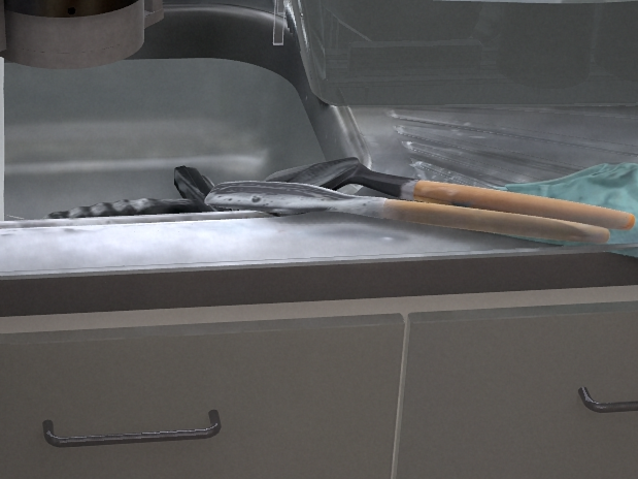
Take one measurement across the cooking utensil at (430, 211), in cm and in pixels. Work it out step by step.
Physical size ≈ 29.2 cm
Opposite edges: (211, 190), (607, 228)
Apparent size = √((607 − 211)² + (228 − 190)²) = 398 px
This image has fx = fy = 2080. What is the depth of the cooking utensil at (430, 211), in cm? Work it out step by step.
Depth = focal length × physical size ÷ apparent size = 2080 × 29.2 ÷ 398 = 152.6 cm
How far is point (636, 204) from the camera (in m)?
1.54
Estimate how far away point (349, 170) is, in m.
1.56
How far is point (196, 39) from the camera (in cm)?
182.4
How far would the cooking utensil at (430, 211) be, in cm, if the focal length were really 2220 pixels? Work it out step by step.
Depth = focal length × physical size ÷ apparent size = 2220 × 29.2 ÷ 398 = 162.9 cm
